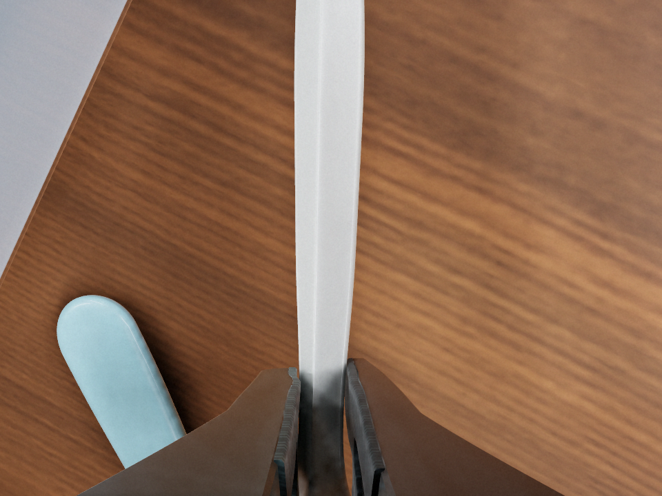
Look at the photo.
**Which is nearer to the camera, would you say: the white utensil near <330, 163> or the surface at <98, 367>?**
Going with the white utensil near <330, 163>.

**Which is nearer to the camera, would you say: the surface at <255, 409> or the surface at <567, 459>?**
Going with the surface at <255, 409>.

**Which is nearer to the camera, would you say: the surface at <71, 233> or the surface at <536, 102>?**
Going with the surface at <536, 102>.

